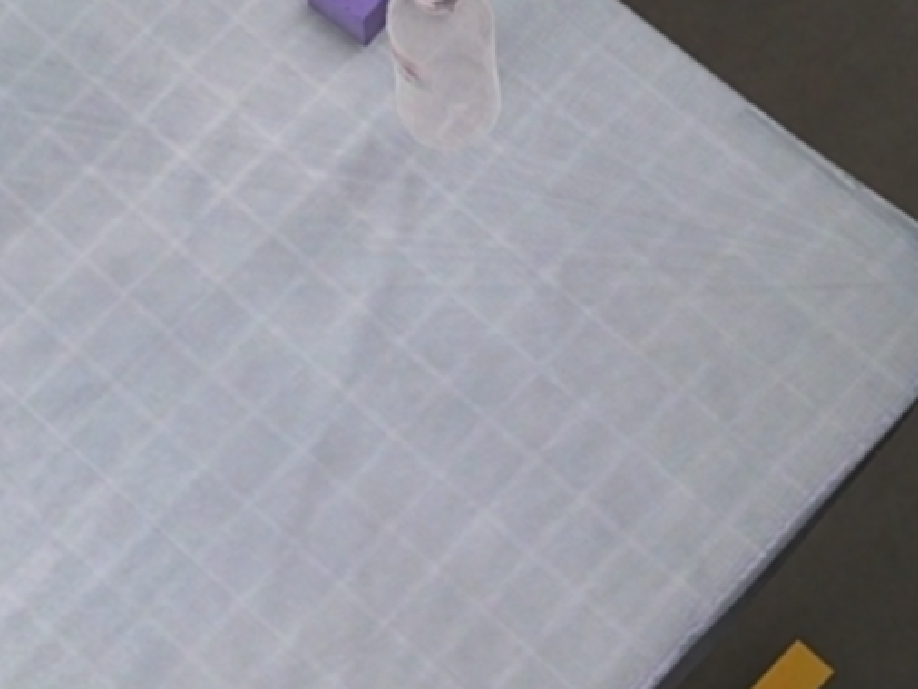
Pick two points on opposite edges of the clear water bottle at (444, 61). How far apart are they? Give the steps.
Real size ≈ 6.3 cm
Edges: (394, 66), (495, 56)
Size in pixels = sqrt((495 - 394)^2 + (66 - 56)^2) = 101 px
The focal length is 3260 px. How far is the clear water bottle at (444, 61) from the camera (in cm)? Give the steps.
Distance = focal length * real size / size in pixels = 3260 * 6.3 / 101 = 203.3 cm
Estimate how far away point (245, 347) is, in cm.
210.8
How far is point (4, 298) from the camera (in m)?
2.121
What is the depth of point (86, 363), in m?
2.106
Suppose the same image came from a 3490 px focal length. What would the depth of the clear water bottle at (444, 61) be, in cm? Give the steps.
Distance = focal length * real size / size in pixels = 3490 * 6.3 / 101 = 217.7 cm
